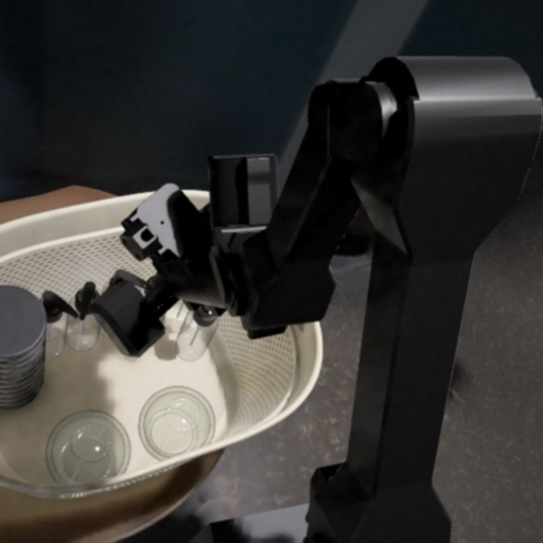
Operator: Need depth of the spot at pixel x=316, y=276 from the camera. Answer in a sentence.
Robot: It's 21.4 inches away.
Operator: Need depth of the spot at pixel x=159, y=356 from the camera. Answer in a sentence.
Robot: It's 38.5 inches away.
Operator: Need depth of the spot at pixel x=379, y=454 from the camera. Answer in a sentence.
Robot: It's 16.3 inches away.
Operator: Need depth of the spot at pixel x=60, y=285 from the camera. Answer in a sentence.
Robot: It's 35.3 inches away.
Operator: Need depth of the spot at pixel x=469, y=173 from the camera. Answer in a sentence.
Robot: It's 13.7 inches away.
